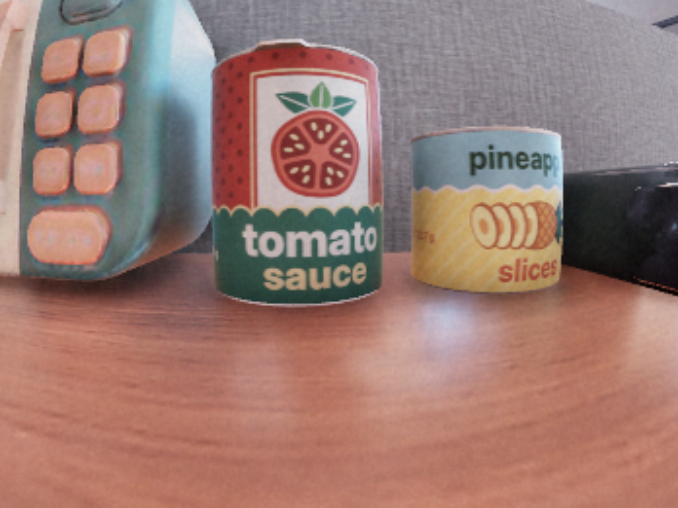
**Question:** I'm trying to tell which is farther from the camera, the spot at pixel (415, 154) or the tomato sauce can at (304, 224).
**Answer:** spot at pixel (415, 154)

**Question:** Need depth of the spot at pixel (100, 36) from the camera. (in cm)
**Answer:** 10

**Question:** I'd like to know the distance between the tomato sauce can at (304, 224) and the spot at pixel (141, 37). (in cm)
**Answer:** 9

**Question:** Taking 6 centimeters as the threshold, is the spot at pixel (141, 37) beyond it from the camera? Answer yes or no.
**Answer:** Yes.

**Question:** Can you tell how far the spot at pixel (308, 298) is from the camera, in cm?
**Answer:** 11

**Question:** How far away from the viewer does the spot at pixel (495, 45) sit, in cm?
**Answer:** 21

